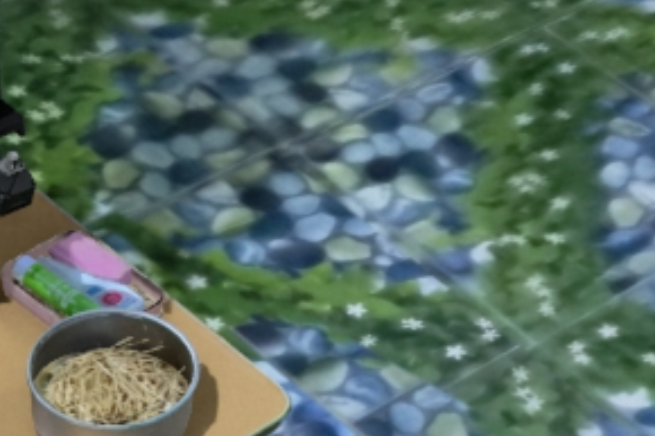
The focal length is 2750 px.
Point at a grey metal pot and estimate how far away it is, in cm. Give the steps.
Position in the image: (120, 326)
Opposite edges: (29, 388), (194, 388)
Apparent size = 194 - 29 = 165 px
Real size ≈ 10.9 cm
Depth = focal length * real size / apparent size = 2750 * 10.9 / 165 = 181.7 cm
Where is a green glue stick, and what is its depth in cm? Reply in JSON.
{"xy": [59, 297], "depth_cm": 193.0}
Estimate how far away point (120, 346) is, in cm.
191.8
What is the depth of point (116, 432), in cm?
181.6
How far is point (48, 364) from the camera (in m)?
1.890
